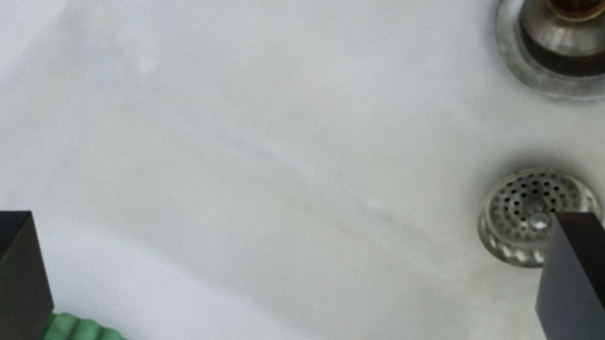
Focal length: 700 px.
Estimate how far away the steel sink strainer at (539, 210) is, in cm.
47.8
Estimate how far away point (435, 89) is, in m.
0.46
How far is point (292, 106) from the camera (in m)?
0.48
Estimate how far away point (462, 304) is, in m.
0.54
